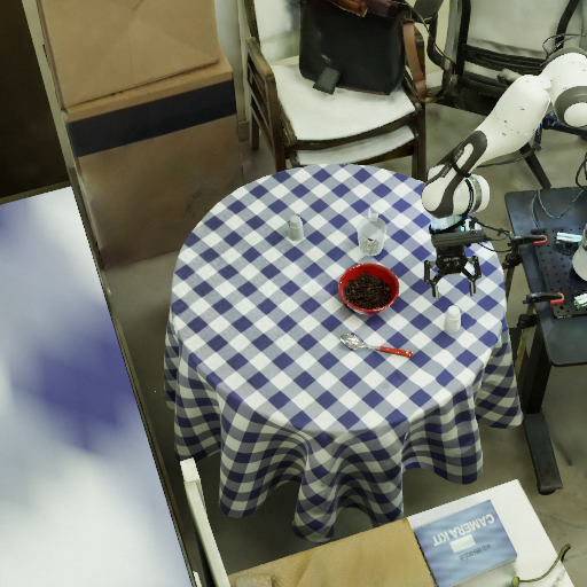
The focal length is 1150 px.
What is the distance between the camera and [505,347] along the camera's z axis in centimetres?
312.2

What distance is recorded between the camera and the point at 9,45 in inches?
152.76

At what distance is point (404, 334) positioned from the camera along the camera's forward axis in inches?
119.71

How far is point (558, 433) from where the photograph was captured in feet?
12.126

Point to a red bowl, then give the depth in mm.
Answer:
[374, 267], 3117 mm

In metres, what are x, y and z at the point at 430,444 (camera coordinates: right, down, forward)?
(0.368, 0.405, 3.098)

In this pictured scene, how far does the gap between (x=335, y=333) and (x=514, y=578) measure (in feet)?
2.640

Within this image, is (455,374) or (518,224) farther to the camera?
(518,224)

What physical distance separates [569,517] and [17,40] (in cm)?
236.5

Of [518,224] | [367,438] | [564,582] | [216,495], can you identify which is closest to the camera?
[564,582]

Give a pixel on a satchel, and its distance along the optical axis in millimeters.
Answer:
[358,60], 3828 millimeters

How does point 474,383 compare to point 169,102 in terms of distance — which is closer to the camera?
point 474,383

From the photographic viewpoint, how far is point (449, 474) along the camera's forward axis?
10.424ft

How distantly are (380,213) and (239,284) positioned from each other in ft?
1.535

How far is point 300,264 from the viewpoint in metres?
3.195

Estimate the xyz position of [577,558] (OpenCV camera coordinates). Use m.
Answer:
(0.844, 0.790, 3.435)

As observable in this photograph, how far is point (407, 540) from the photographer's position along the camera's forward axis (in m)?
2.600

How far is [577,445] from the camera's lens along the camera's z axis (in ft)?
12.036

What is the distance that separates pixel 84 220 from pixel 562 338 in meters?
1.906

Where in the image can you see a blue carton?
(477,539)
